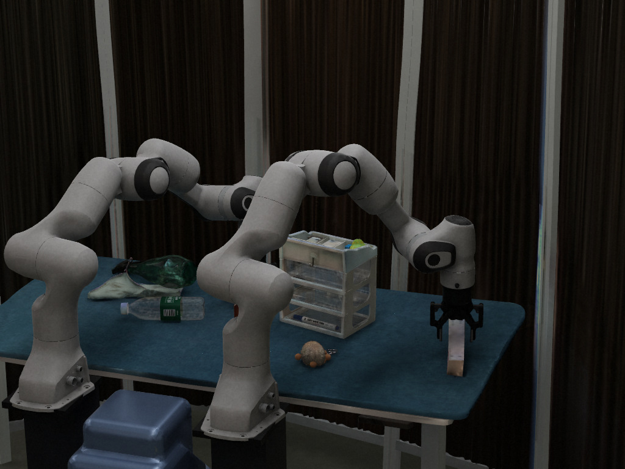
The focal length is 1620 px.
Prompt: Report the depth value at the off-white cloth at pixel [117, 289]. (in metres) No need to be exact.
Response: 4.6

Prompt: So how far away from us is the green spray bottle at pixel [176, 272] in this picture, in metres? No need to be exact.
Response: 4.6

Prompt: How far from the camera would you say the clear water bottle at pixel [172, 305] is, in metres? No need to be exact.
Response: 4.4

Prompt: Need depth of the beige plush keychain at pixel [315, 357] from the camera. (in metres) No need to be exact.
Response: 4.1

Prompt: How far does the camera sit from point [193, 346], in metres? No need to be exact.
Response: 4.3

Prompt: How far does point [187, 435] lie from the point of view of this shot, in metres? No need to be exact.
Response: 3.9

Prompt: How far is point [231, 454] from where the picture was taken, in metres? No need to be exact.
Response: 3.9

